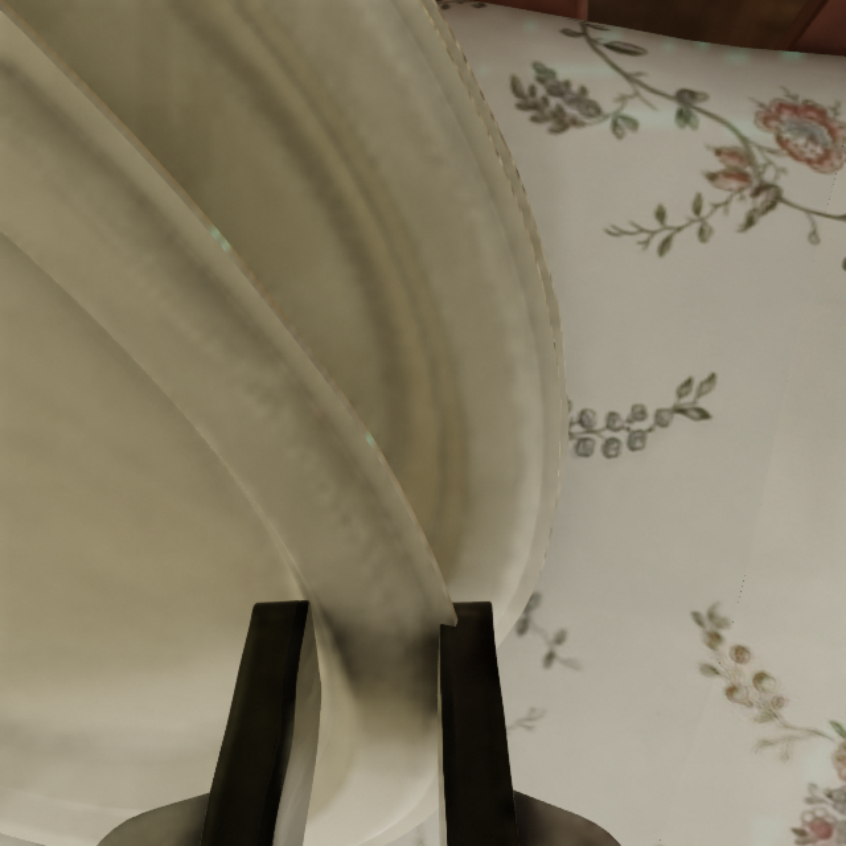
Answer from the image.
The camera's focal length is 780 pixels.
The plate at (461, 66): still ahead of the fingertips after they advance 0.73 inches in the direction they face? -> yes
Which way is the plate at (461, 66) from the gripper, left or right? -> right
